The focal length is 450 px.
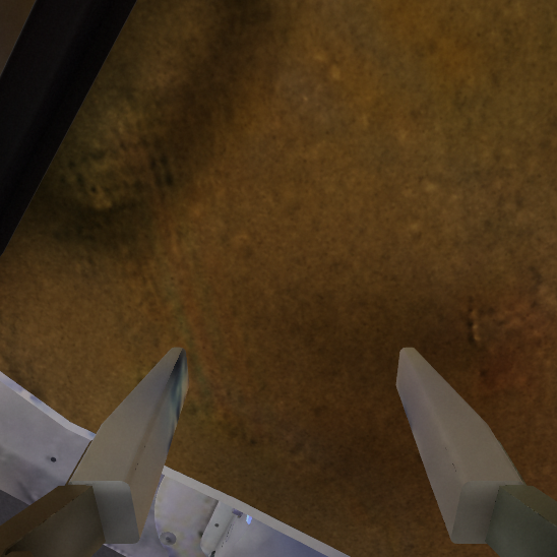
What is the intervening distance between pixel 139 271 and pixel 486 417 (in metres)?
0.31

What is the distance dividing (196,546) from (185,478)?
32.2 centimetres

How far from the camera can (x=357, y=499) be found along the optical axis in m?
0.39

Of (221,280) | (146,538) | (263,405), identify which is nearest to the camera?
(221,280)

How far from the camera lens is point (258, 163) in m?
0.33

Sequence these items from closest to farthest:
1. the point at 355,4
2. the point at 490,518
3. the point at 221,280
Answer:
1. the point at 490,518
2. the point at 355,4
3. the point at 221,280

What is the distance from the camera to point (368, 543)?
15.94 inches

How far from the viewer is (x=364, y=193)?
1.078 ft

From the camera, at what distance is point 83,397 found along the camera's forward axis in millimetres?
379

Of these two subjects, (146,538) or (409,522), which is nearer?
(409,522)

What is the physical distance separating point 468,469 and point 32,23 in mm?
199

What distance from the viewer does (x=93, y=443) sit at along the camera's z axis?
0.363 feet

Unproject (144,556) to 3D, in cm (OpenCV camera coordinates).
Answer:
(-20.3, 42.3, 67.2)

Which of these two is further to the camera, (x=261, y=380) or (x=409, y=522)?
(x=409, y=522)

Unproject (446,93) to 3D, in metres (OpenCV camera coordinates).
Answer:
(0.114, -0.125, 0.310)

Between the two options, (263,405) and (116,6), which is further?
(263,405)

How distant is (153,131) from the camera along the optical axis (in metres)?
0.32

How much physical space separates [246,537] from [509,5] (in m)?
0.54

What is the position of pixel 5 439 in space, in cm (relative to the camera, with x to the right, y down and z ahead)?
(-38.2, 22.6, 63.0)

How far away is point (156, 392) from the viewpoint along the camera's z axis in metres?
0.13

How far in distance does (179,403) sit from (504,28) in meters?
0.31

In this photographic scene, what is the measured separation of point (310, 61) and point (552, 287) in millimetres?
243

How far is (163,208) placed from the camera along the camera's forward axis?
1.107ft
